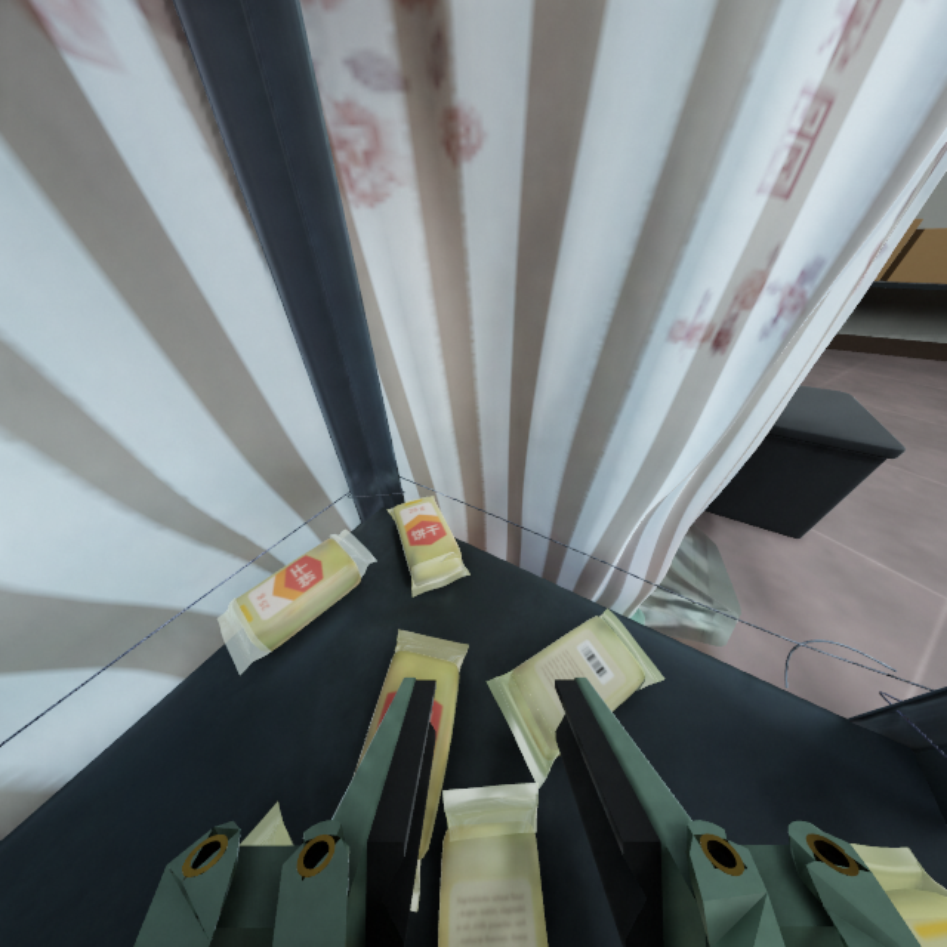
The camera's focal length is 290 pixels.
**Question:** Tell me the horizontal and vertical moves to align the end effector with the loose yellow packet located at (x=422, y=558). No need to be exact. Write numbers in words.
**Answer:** left four centimetres, up three centimetres

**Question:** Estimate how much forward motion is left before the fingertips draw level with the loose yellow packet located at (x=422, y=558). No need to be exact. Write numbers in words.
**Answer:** nine centimetres

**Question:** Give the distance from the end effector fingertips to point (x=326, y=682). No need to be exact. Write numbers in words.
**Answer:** eleven centimetres

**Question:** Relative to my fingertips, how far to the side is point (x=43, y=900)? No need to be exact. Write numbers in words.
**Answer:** left seventeen centimetres

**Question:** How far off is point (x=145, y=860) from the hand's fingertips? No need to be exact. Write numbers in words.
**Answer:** sixteen centimetres

